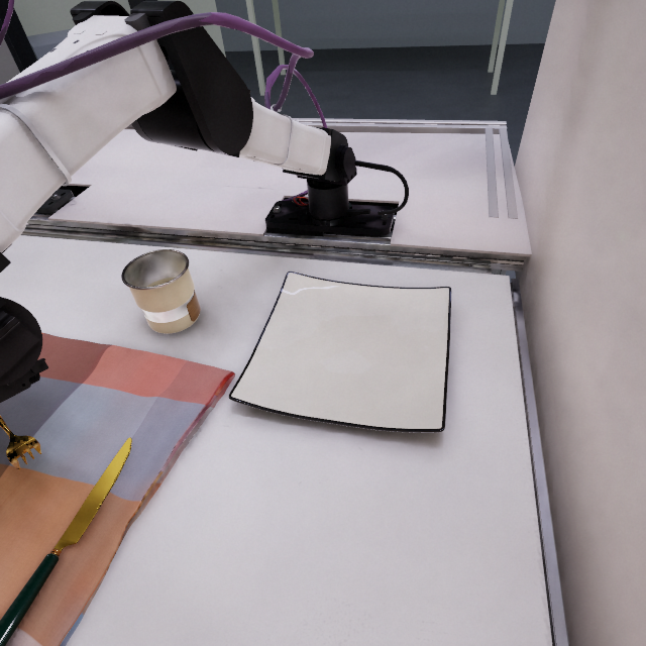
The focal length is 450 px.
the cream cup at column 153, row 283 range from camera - 23.0 inches
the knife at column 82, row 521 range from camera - 15.3 inches
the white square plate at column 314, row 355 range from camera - 20.2 inches
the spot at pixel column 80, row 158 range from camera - 11.7 inches
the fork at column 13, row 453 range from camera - 15.1 inches
